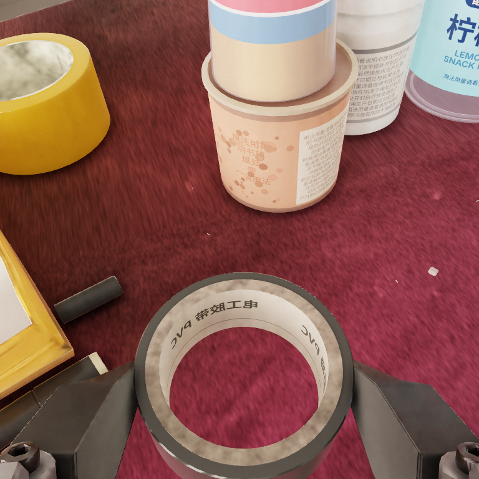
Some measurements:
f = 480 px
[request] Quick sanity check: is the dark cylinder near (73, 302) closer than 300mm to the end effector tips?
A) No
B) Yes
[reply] B
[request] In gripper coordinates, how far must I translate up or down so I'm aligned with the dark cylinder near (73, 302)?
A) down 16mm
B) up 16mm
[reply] A
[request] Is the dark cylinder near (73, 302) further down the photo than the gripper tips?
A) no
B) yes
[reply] A
